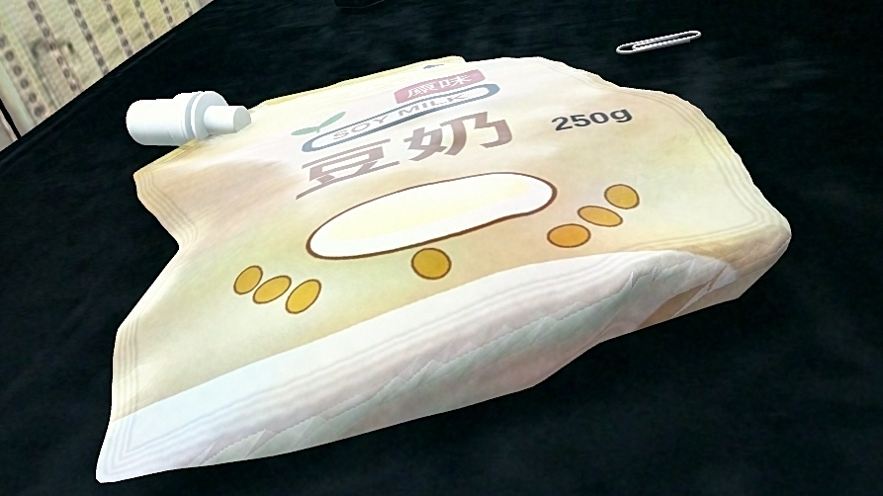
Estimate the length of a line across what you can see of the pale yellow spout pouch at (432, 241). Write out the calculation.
True size: about 12.5 cm
Edges: (149, 287), (758, 189)
Size in pixels = sqrt((758 - 149)^2 + (287 - 189)^2) = 617 px
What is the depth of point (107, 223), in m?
0.23
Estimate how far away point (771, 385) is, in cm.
12.2
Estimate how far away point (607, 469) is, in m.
0.12
